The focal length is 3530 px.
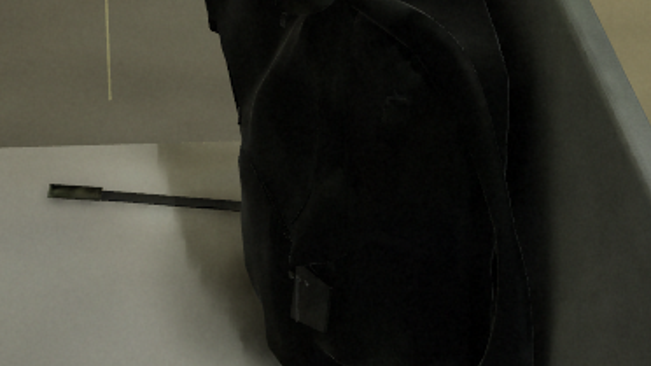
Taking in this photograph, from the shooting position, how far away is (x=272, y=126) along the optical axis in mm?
2931

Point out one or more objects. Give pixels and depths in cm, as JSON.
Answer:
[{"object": "black backpack", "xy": [363, 281], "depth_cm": 289.7}]

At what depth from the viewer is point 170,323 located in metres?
3.07

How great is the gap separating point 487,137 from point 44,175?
601 millimetres

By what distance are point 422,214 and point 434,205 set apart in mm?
12

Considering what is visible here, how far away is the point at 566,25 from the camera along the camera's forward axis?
9.035 ft

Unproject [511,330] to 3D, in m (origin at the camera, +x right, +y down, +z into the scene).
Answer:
(0.150, 0.118, 2.842)

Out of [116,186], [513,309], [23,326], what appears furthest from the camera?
[116,186]

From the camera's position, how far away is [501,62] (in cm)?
288.7

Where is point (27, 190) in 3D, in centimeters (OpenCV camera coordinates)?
(-27.5, 0.6, 325.5)

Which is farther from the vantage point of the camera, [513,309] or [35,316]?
[35,316]

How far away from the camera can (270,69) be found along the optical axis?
2.95 m

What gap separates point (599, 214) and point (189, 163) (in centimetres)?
72.9

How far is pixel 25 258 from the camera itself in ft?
10.34

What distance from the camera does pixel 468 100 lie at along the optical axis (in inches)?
110.97

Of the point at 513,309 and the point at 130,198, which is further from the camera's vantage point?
the point at 130,198

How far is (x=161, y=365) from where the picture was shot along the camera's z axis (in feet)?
9.89

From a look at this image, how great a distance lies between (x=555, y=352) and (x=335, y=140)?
251 millimetres
